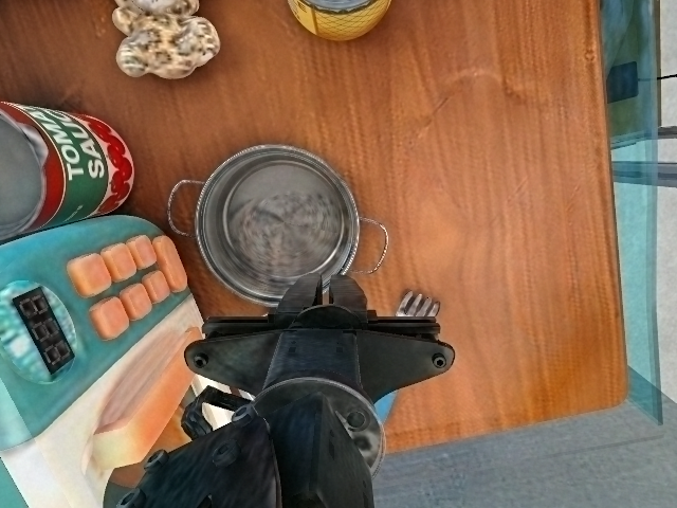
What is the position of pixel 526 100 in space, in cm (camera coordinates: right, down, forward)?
(11.8, -9.6, 24.4)

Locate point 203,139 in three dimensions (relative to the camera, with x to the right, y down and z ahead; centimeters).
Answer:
(-8.7, -7.4, 25.2)

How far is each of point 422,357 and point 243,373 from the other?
2.69 inches

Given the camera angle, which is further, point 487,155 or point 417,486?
point 417,486

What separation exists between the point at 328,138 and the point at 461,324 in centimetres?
16.0

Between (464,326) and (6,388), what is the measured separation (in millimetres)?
252

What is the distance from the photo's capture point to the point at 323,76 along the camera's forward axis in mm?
242

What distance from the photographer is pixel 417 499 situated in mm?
359

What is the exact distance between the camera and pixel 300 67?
24.1 cm

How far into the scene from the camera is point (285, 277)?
0.272m

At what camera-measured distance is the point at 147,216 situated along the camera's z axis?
265 mm

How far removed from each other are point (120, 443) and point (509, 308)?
245mm

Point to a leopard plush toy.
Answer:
(178, 47)

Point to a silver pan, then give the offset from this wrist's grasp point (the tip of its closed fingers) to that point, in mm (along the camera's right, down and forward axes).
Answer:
(263, 237), offset (-45, -34, 56)

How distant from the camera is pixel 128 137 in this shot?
0.252 meters

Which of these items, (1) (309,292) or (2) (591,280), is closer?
(1) (309,292)

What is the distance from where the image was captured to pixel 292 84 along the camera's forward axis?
24.4 cm

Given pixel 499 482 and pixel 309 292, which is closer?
pixel 309 292

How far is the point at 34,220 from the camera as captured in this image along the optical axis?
7.25 inches

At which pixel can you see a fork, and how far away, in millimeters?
(413,306), 275 millimeters
